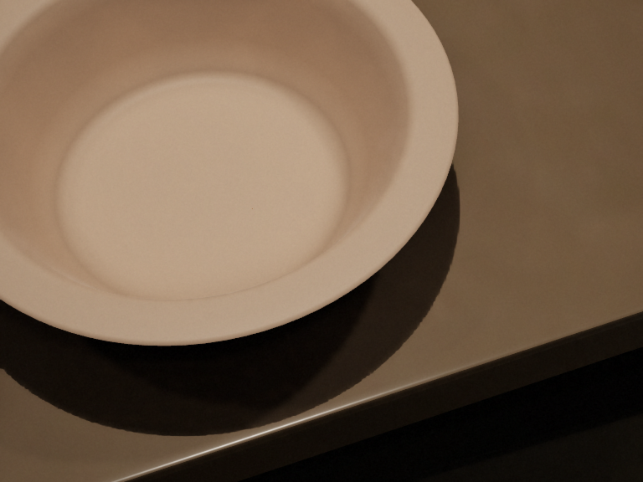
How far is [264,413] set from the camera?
38.7cm

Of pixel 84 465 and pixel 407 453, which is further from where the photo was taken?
pixel 407 453

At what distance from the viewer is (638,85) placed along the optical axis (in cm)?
44.8

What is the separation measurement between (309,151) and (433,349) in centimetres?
8.1

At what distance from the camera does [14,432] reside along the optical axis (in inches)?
15.23

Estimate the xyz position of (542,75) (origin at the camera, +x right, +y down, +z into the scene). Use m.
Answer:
(0.074, -0.055, 0.453)

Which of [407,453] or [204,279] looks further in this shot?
[407,453]

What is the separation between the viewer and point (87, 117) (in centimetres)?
44.4

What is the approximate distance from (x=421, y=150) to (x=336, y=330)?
60mm

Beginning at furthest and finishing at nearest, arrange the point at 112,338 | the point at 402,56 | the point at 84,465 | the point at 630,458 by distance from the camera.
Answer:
the point at 630,458 > the point at 402,56 > the point at 84,465 > the point at 112,338

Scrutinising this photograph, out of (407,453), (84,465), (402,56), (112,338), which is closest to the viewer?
(112,338)

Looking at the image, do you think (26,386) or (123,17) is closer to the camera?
(26,386)

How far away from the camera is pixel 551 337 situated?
0.396 m

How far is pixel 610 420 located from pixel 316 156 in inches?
5.86

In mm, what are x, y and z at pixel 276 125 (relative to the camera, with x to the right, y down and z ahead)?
(-15, -38, 442)

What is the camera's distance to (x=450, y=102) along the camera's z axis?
0.395m

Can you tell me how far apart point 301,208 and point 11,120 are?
94mm

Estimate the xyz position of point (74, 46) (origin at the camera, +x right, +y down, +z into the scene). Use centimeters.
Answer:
(-7.9, -6.3, 43.6)

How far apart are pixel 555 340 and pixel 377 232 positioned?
0.067 meters

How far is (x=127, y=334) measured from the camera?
1.167ft

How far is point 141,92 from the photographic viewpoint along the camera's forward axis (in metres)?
0.451

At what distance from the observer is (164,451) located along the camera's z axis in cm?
38.1

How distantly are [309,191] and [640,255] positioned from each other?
0.104 m
